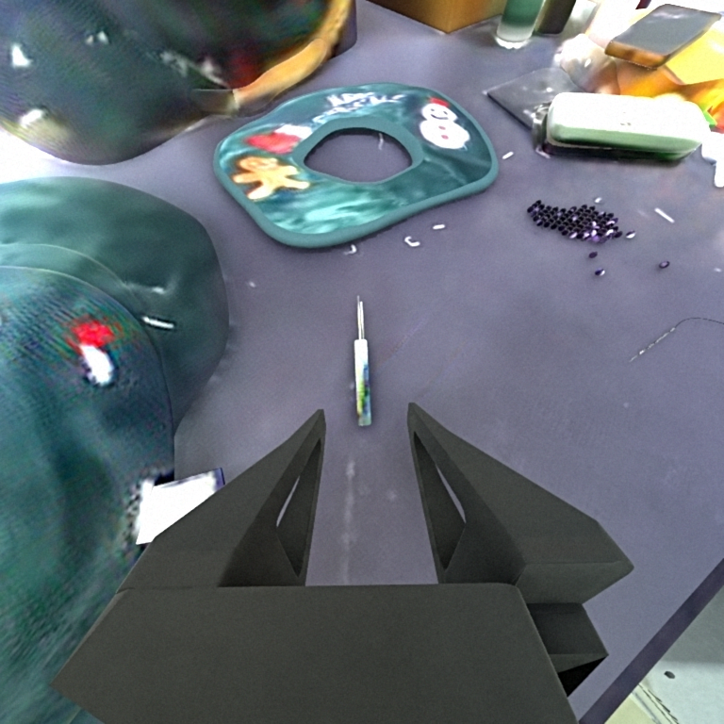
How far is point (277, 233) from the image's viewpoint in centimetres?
20.8

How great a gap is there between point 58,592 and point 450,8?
2.567ft

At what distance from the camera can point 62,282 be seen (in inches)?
5.98

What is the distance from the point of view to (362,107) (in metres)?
0.29

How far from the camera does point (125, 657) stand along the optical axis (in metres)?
0.03

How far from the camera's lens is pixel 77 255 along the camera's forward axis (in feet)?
0.59

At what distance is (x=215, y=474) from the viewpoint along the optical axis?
10.9 cm

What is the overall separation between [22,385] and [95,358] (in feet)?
0.11

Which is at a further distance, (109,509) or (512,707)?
(109,509)

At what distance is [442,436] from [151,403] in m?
0.16

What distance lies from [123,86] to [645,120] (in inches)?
23.23

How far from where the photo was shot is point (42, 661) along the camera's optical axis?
0.282 ft

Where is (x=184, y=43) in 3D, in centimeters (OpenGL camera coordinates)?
(-22.2, 39.7, -27.1)

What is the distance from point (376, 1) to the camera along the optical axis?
1.395 feet

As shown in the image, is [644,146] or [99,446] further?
[644,146]

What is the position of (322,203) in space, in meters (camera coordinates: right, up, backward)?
(-0.040, 0.162, -0.222)

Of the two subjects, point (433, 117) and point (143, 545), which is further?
point (433, 117)
